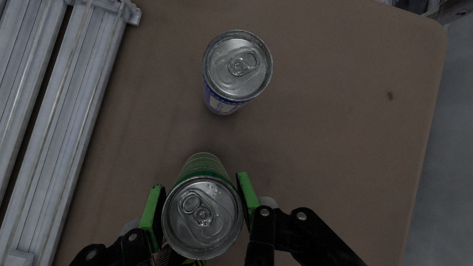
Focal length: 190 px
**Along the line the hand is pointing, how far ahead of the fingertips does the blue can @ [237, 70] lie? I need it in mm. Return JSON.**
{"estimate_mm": 12}

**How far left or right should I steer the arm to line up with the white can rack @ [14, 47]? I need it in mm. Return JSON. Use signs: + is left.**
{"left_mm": 229}

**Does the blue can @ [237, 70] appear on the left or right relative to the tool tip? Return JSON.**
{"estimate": "right"}

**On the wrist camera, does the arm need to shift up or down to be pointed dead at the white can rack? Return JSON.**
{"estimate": "up"}

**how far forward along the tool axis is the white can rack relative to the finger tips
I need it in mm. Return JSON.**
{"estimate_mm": 161}

